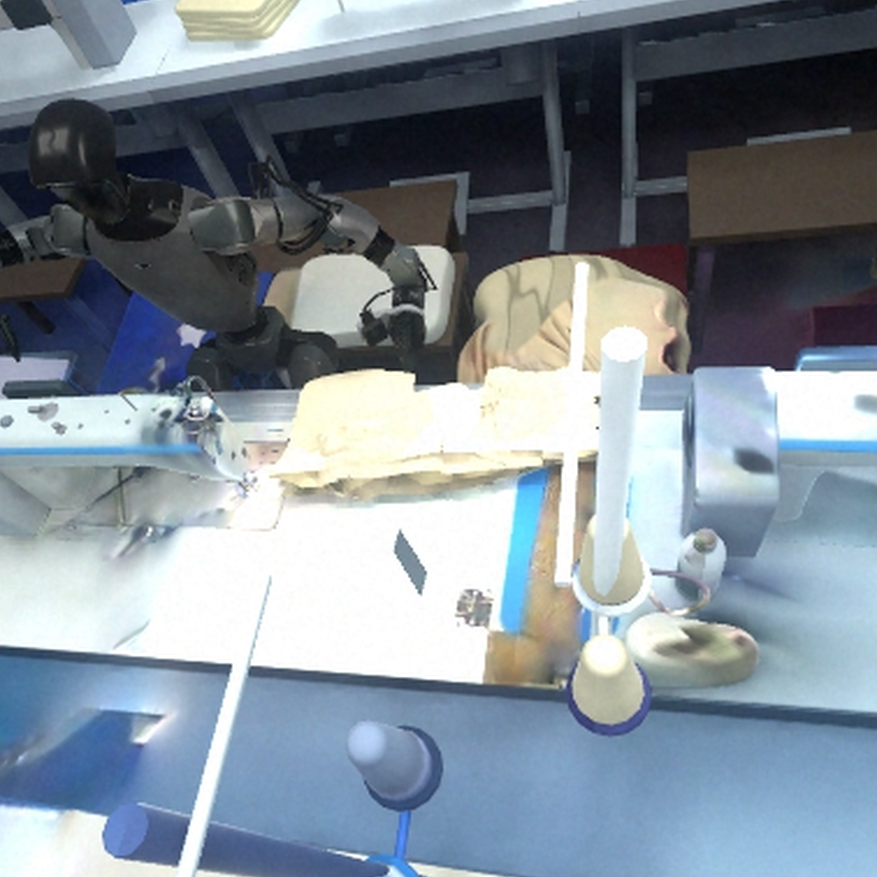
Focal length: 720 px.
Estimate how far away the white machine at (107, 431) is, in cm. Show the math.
Real span ≈ 10.8 cm
Endpoints: (105, 465), (110, 397)
Apparent span = √((110 − 105)² + (465 − 397)²) = 68 px
Depth = focal length × real span / apparent span = 720 × 10.8 / 68 = 114.4 cm
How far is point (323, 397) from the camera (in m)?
1.271
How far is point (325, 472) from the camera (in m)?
1.139
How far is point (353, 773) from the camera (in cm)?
103.0
